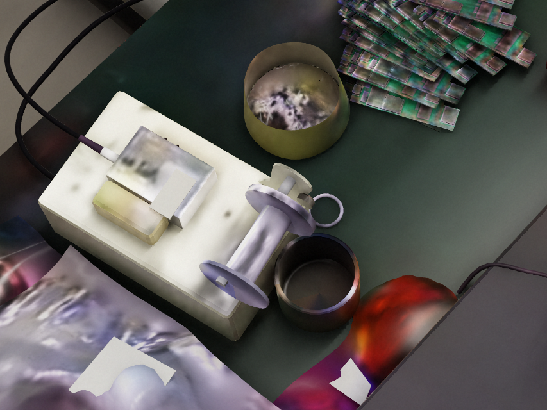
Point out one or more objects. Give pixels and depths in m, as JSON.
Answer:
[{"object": "stacked board", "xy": [367, 24], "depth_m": 1.240}, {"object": "white box", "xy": [129, 159], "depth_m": 1.135}, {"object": "dark round pot", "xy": [328, 293], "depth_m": 1.180}, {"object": "yellow container", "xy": [330, 129], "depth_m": 1.199}]

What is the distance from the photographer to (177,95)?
4.104ft

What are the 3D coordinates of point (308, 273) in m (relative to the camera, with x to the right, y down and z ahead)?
(0.026, 0.052, 1.187)

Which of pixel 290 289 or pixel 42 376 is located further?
pixel 290 289

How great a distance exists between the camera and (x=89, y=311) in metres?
1.136

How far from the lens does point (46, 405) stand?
3.480 ft

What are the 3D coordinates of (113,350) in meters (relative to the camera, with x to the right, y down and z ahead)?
(-0.109, 0.099, 1.079)

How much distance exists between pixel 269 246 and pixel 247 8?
0.894 ft

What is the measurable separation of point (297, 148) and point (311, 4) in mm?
136

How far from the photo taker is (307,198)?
110.2 centimetres

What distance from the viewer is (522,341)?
1137mm

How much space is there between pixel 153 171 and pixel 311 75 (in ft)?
0.577

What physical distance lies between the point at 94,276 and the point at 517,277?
1.012 ft

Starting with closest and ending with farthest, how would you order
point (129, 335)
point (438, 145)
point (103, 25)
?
1. point (129, 335)
2. point (438, 145)
3. point (103, 25)

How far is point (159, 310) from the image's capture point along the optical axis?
1189mm

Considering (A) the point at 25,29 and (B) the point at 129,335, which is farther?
(A) the point at 25,29

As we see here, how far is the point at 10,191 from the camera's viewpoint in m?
1.232

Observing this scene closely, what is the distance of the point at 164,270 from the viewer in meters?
1.128
